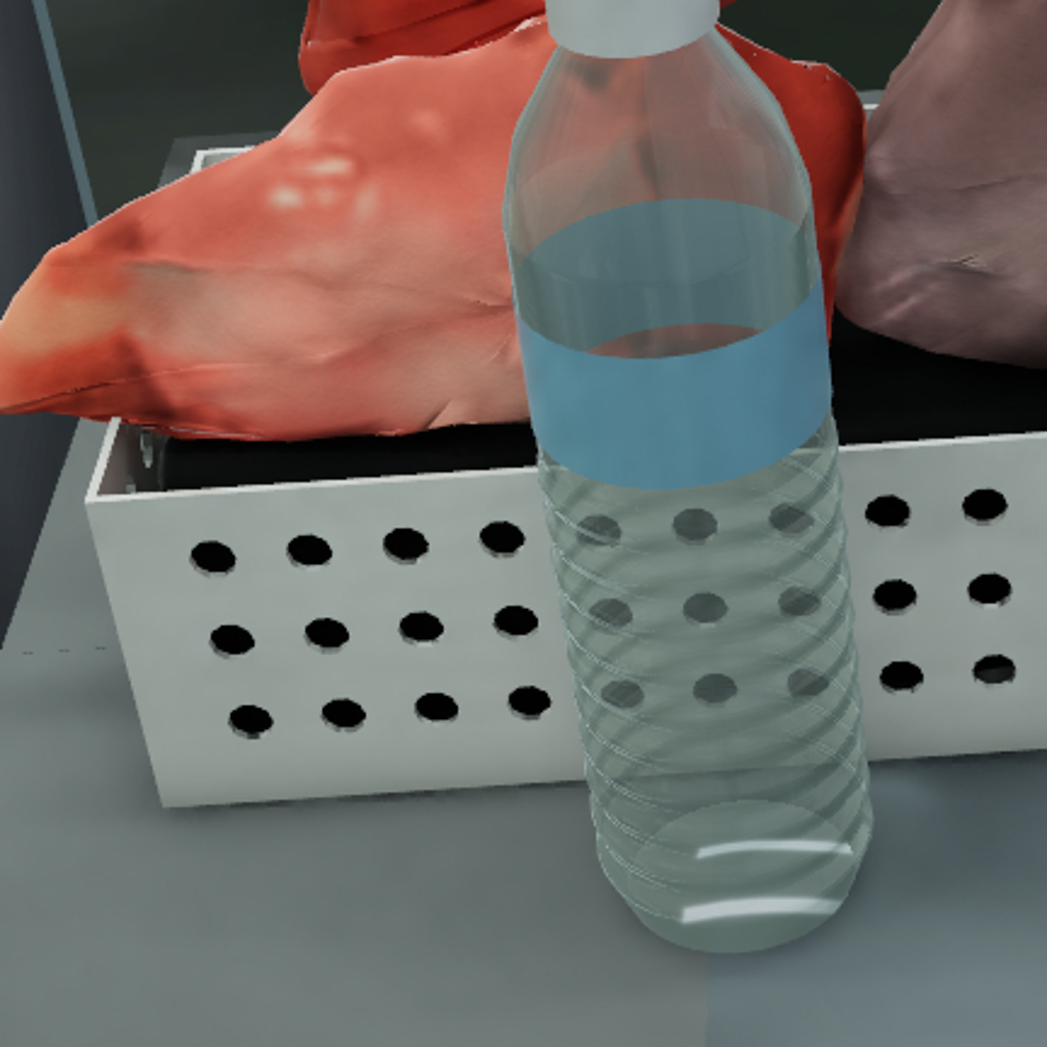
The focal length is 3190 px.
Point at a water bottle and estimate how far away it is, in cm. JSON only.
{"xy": [737, 459], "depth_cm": 57.7}
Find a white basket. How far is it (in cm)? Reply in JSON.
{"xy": [1021, 628], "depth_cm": 67.7}
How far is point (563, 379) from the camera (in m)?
0.57
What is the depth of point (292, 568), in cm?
66.1
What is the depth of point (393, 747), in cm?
69.0
